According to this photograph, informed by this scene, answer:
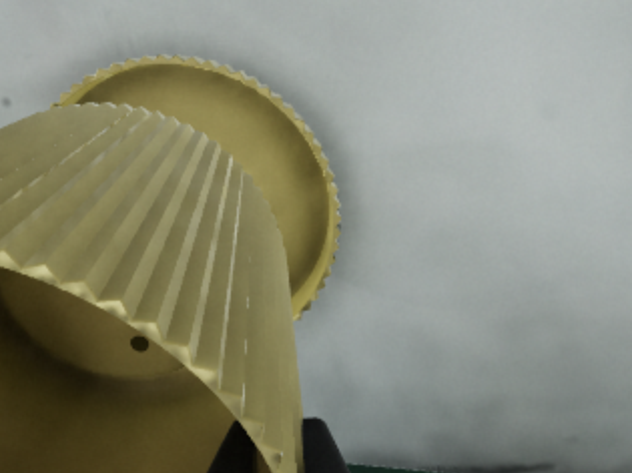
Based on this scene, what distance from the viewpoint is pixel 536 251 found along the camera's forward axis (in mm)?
239

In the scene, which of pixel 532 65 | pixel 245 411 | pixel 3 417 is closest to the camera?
pixel 245 411

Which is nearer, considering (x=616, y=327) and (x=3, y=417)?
(x=3, y=417)

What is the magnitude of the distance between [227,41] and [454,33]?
2.41 inches

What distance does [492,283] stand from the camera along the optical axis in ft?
0.799

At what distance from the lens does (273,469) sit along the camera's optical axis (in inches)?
3.77

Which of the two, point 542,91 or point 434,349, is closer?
point 542,91

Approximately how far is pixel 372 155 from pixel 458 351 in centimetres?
7.0

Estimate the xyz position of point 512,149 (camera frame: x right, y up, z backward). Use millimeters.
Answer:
(55, 24, -228)

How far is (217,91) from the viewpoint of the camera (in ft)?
0.728

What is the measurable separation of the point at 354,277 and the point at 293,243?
0.022m

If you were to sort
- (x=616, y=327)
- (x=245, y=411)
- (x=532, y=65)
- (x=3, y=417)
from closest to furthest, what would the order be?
(x=245, y=411)
(x=3, y=417)
(x=532, y=65)
(x=616, y=327)

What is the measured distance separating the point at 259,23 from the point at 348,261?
7.5cm

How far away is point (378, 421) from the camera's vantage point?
0.265m

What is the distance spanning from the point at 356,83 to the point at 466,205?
48 mm

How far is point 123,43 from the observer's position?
0.222 meters

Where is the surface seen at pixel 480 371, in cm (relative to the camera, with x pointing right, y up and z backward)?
(5.2, -4.3, -25.5)

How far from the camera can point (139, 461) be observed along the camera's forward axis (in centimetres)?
18.1

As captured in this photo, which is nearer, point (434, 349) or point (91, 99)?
point (91, 99)

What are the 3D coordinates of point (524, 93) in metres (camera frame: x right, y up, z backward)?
(0.057, 0.039, -0.222)

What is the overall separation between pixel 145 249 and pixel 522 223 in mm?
157

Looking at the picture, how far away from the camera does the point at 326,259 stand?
0.228 metres

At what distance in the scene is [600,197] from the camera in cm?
23.2
